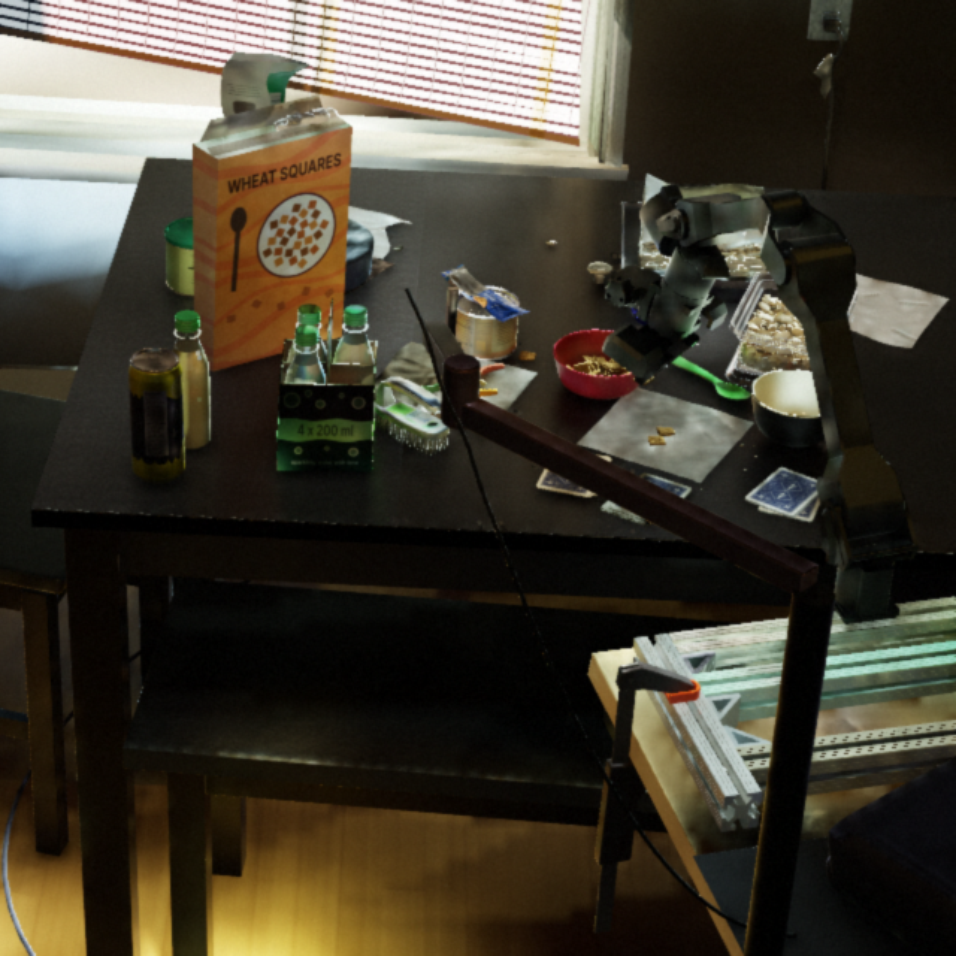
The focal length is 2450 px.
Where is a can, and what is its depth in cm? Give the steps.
Position in the image: (151, 433)
Endpoints: (154, 348), (159, 483)
Span in pixels = sqrt((159 - 154)^2 + (483 - 348)^2) = 135 px
True span: about 15.6 cm
Distance from the camera = focal length * true span / span in pixels = 2450 * 15.6 / 135 = 283.1 cm
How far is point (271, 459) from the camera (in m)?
2.85
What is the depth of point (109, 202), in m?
4.13
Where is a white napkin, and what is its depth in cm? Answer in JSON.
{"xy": [649, 411], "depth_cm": 298.1}
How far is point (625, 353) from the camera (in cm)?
284.2
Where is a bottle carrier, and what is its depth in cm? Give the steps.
Position in the image: (338, 427)
Endpoints: (324, 470), (329, 317)
Span in pixels = sqrt((329 - 324)^2 + (470 - 317)^2) = 153 px
True span: about 18.0 cm
Distance from the camera = focal length * true span / span in pixels = 2450 * 18.0 / 153 = 288.2 cm
